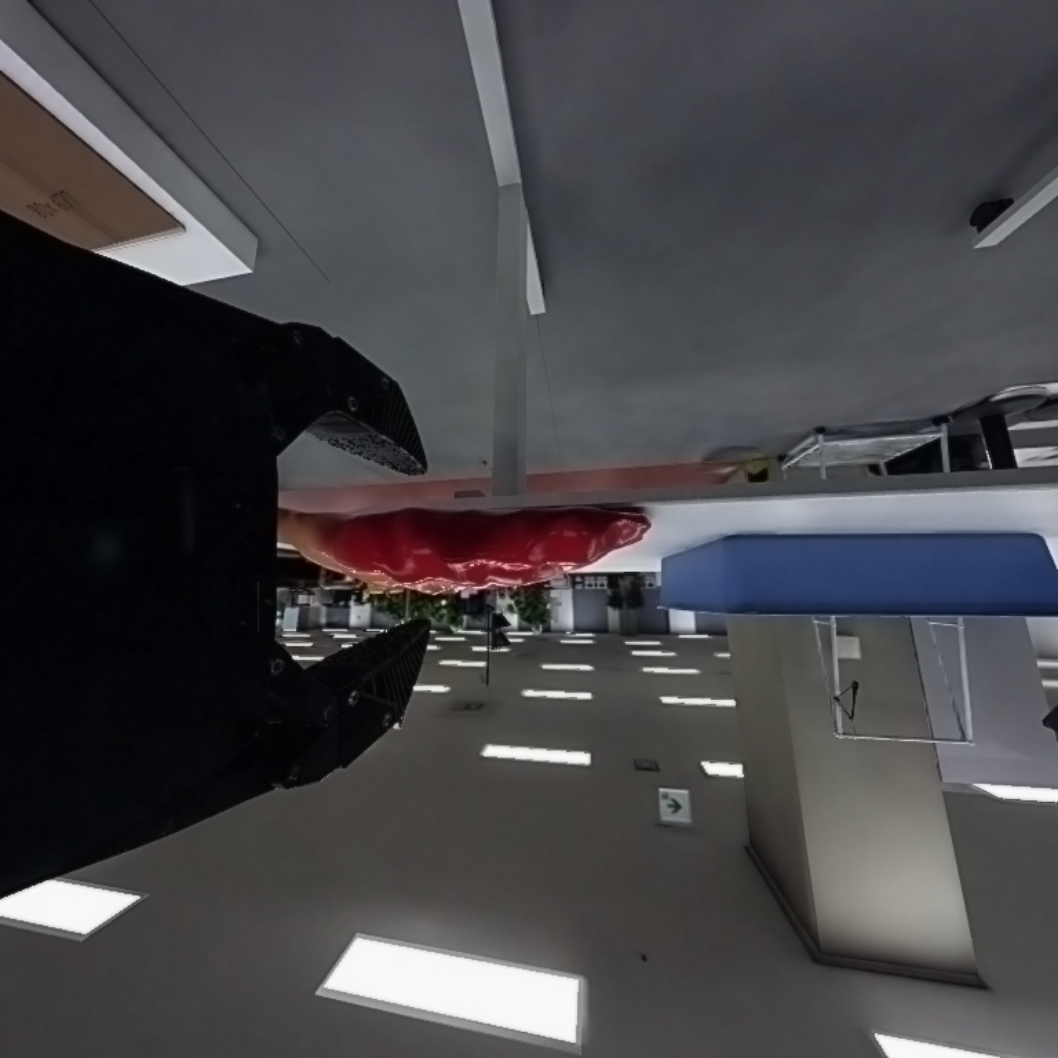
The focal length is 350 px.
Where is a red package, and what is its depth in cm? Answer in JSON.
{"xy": [431, 558], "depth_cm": 19.9}
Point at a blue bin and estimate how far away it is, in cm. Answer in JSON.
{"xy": [817, 582], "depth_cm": 29.9}
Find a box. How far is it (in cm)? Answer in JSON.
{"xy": [196, 258], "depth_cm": 78.0}
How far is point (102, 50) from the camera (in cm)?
54.3
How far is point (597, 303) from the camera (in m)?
1.030
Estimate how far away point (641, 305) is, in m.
1.037
